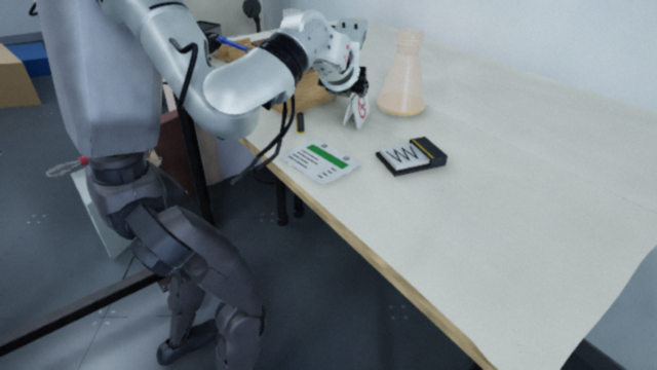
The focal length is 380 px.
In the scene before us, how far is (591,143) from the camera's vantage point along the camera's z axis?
2.392 feet

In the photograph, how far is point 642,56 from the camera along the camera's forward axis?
2.737 feet

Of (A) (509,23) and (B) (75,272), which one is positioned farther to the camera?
(B) (75,272)

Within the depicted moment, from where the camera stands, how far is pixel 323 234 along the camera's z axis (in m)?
1.627

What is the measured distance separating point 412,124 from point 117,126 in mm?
525

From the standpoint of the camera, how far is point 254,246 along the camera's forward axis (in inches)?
61.62

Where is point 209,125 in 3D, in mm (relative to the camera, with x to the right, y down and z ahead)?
(-127, -63, 408)

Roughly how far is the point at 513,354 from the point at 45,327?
4.181 ft

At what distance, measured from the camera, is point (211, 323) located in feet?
4.063

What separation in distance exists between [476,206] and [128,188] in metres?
0.568

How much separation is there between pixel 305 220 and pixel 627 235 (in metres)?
1.282

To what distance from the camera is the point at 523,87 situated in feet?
3.092

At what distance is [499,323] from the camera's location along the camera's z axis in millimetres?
412

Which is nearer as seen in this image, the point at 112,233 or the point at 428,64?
the point at 428,64

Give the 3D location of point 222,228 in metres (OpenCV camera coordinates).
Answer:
(-0.457, 0.188, 1.643)

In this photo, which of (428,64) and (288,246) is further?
(288,246)

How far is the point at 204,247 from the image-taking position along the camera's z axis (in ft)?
2.248
